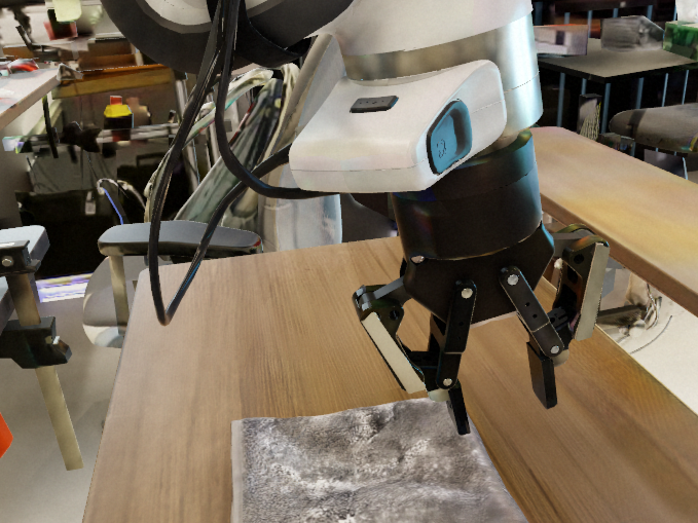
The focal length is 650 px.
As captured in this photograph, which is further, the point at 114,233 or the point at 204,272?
the point at 114,233

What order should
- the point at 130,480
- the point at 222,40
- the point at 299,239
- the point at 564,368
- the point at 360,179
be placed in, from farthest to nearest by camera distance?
the point at 299,239 > the point at 564,368 > the point at 130,480 > the point at 360,179 > the point at 222,40

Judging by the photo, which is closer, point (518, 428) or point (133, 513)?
point (133, 513)

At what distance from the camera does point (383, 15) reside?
266 millimetres

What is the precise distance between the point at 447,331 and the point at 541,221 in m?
0.08

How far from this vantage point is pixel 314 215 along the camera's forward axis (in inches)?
48.03

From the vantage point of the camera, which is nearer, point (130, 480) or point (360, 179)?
point (360, 179)

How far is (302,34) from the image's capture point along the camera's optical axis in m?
0.27

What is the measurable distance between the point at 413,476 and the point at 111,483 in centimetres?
21.3

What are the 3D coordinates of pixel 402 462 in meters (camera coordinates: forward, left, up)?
(0.439, -0.036, -0.136)

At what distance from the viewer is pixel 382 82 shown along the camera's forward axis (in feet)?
0.91

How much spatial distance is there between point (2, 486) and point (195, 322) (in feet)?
3.73

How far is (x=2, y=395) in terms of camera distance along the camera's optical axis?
184.5cm

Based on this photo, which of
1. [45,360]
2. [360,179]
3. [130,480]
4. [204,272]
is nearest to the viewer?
[360,179]

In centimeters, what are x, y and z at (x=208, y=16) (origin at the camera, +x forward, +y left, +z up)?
(25.4, 5.4, 9.4)

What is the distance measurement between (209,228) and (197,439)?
19.2cm

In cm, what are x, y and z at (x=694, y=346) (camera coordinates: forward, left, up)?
(185.7, -99.2, -24.5)

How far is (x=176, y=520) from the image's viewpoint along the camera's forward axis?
427mm

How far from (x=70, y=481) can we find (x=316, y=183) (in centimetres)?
148.4

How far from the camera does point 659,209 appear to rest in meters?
0.54

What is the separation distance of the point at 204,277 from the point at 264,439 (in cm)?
35.6

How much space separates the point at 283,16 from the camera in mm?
253

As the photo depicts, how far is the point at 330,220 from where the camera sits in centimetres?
130.0
